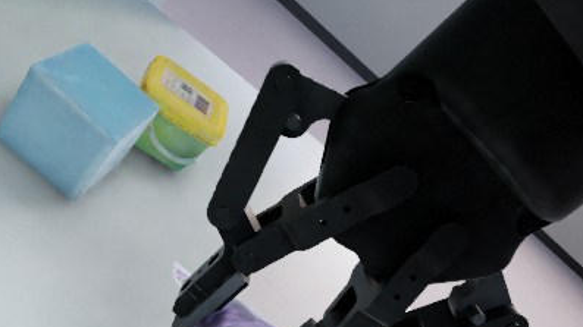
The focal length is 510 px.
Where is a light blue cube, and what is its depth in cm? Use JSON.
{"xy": [56, 107], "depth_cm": 33.2}
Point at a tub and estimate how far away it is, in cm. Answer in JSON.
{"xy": [179, 142], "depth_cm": 44.4}
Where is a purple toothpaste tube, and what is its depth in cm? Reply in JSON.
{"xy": [244, 316], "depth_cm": 18.3}
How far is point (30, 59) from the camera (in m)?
0.430
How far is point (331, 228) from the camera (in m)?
0.171
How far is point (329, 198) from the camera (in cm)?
16.8
